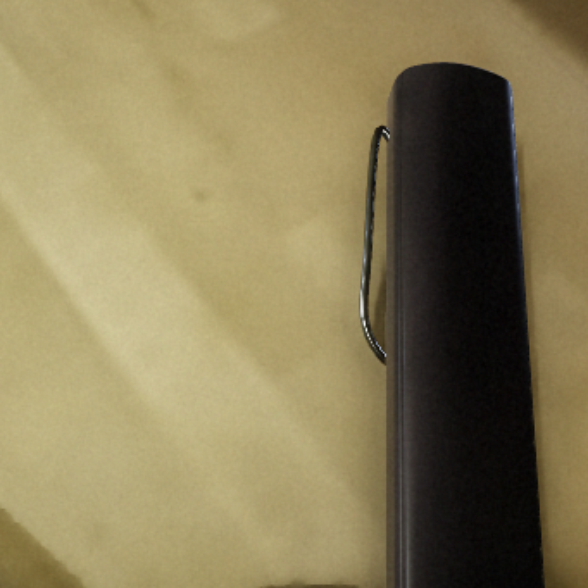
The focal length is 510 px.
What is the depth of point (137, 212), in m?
0.124
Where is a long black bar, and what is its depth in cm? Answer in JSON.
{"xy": [440, 412], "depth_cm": 9.2}
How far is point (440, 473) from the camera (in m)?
0.089
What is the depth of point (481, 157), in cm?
10.6
